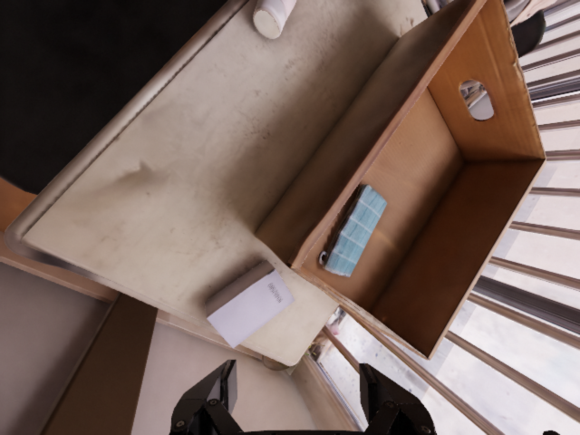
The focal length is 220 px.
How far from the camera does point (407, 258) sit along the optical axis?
0.387 m

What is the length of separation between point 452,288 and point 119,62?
616 millimetres

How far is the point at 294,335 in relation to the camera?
0.325 m

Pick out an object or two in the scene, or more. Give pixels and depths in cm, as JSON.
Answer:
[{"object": "blue checked folded cloth", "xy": [357, 214], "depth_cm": 31.1}, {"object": "brown cardboard box", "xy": [466, 189], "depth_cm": 38.2}, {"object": "small white carton", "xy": [258, 284], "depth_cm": 24.9}]

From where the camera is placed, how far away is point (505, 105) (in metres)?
0.297

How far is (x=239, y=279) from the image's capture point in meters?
0.268

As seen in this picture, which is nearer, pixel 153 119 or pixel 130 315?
pixel 153 119

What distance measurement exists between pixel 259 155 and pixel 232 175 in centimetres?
4.0

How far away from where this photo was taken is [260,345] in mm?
304

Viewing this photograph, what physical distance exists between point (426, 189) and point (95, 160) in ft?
1.508

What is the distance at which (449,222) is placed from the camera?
37.0cm

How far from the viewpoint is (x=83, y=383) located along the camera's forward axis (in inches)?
12.64

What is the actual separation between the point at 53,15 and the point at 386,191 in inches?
21.63

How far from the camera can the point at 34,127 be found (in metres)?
0.319

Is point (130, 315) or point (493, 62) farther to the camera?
point (130, 315)

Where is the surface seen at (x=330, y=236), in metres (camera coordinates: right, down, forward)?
(0.059, 0.028, 0.315)

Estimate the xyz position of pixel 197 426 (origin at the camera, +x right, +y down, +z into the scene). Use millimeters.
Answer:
(-44, 99, 102)

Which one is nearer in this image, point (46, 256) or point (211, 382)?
point (211, 382)
